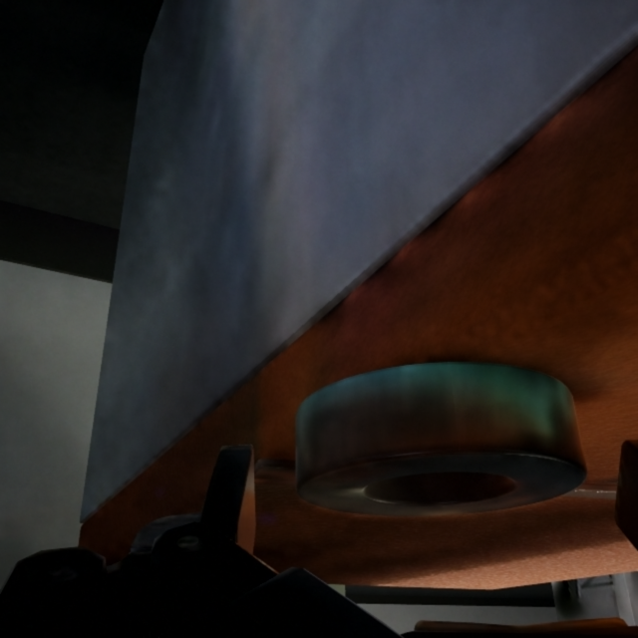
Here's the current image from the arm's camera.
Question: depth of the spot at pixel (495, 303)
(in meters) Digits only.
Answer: 0.128

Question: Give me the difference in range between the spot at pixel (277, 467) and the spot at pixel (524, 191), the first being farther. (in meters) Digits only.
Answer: 0.072

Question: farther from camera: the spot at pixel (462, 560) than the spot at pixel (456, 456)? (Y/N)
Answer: Y.

